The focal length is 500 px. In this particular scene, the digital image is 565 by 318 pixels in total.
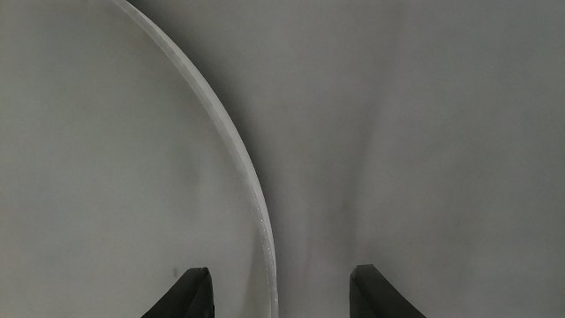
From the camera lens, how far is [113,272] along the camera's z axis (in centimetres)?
16.5

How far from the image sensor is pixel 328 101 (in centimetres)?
12.5

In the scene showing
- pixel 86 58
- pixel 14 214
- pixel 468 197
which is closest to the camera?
pixel 468 197

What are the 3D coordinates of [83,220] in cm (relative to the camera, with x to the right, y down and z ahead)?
(-6.5, 2.0, 16.3)

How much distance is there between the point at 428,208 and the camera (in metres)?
0.123

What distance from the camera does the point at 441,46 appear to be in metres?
0.111

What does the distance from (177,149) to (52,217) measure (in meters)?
0.059

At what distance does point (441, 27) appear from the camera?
0.361ft

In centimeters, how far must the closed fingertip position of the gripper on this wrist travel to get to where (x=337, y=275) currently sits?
2.3

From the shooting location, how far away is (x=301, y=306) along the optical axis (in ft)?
0.480

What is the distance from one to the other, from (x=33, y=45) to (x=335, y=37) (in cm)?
9.3

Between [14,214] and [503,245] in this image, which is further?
[14,214]

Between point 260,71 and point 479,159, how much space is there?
0.058 m

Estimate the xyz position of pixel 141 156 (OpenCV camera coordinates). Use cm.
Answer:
(-4.1, -0.1, 14.7)

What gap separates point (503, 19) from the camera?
0.105 meters

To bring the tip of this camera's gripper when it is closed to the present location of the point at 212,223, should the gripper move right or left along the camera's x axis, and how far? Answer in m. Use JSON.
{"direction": "left", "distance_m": 0.020}

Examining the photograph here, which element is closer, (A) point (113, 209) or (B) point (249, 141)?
(B) point (249, 141)

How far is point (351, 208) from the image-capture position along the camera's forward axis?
131mm

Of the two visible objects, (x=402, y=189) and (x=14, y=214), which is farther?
(x=14, y=214)

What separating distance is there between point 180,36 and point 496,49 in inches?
3.12

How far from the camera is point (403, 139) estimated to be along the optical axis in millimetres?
121

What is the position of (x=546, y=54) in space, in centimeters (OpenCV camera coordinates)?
(5.5, -2.2, 10.4)

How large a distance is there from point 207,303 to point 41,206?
8.8cm

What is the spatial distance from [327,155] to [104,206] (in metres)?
0.075

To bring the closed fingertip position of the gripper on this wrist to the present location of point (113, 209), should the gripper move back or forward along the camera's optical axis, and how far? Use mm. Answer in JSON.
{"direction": "forward", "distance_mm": 36}

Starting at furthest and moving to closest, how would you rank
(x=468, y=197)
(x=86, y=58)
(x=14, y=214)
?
1. (x=14, y=214)
2. (x=86, y=58)
3. (x=468, y=197)

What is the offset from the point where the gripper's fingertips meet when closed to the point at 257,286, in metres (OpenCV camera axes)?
(-0.007, 0.002, 0.024)
